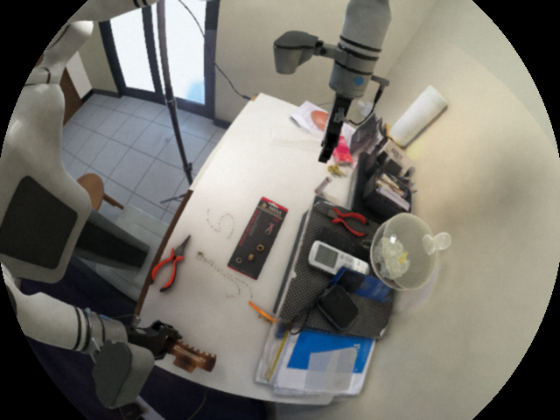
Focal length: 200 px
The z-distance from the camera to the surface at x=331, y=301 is 32.0 centimeters.
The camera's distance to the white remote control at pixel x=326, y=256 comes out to 35.2 centimeters.
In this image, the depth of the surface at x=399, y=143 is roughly 52.8 centimeters.
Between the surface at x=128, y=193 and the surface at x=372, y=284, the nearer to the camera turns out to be the surface at x=372, y=284.
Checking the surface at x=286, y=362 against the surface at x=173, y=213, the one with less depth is the surface at x=286, y=362.
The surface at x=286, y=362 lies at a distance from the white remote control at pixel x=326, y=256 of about 23.0 centimeters.
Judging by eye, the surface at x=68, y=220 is 19.6 centimeters from the camera.
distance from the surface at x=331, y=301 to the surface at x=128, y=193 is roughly 166.6 centimeters
